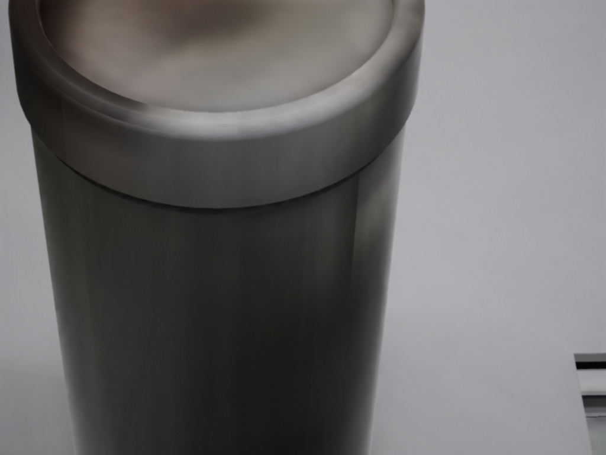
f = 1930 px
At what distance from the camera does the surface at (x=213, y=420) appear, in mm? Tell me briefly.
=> Looks like 458 millimeters.
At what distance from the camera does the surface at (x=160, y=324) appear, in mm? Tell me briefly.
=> Looks like 435 millimeters.
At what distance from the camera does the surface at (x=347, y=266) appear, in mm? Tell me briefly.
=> Looks like 436 millimeters.
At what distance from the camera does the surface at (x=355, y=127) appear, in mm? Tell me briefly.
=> Looks like 400 millimeters.
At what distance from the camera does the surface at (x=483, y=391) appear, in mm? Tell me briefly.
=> Looks like 583 millimeters.
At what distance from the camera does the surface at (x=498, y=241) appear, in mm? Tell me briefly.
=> Looks like 627 millimeters.
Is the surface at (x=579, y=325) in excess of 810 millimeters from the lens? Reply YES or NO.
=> NO
